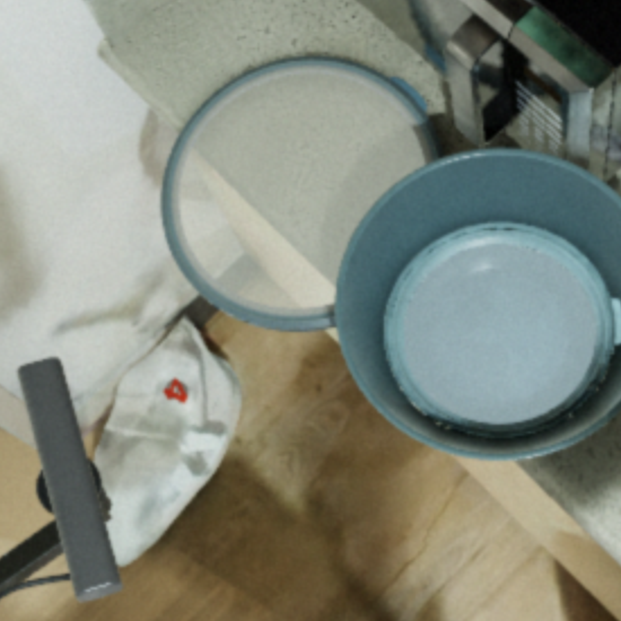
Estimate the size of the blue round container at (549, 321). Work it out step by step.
Real size ≈ 22.1 cm
Edge pixels: (420, 410), (580, 250)
Apparent size = √((580 - 420)² + (410 - 250)²) = 226 px
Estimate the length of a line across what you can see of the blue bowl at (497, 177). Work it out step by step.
Real size ≈ 29.1 cm
Edge pixels: (429, 162), (570, 444)
Apparent size = √((570 - 429)² + (444 - 162)²) = 315 px
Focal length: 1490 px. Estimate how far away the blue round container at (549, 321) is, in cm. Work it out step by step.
Distance from the camera = focal length · real size / apparent size = 1490 · 22.1 / 226 = 145.7 cm
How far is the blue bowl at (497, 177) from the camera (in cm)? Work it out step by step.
Distance from the camera = focal length · real size / apparent size = 1490 · 29.1 / 315 = 137.6 cm
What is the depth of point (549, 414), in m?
1.385
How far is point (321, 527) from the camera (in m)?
2.306
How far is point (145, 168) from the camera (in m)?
1.921
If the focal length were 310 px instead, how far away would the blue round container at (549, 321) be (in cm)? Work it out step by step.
Distance from the camera = focal length · real size / apparent size = 310 · 22.1 / 226 = 30.3 cm
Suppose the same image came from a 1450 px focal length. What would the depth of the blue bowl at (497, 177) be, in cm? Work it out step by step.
Distance from the camera = focal length · real size / apparent size = 1450 · 29.1 / 315 = 134.0 cm
